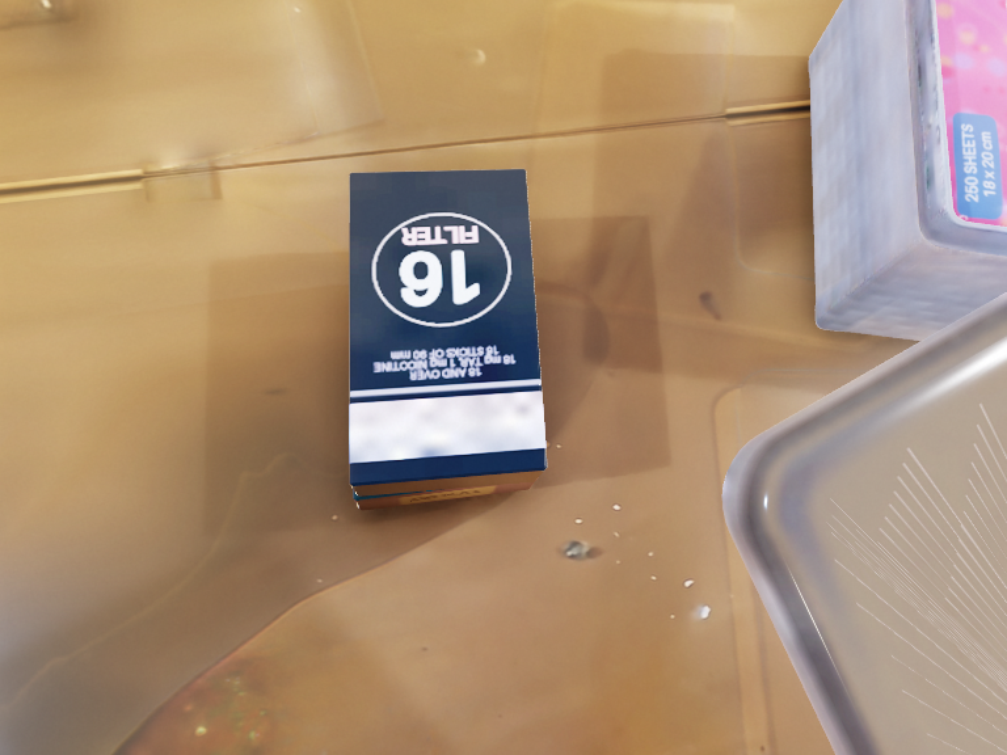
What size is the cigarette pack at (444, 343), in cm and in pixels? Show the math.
True size ≈ 9.7 cm
Edges: (441, 170), (448, 488)
Apparent size = √((448 − 441)² + (488 − 170)²) = 318 px
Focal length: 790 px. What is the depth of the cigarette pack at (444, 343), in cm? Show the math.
Depth = focal length × true size ÷ apparent size = 790 × 9.7 ÷ 318 = 24.1 cm
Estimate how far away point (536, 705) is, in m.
0.251
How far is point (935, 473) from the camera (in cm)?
11.0
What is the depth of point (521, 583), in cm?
26.1
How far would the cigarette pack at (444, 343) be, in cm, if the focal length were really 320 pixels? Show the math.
Depth = focal length × true size ÷ apparent size = 320 × 9.7 ÷ 318 = 9.8 cm
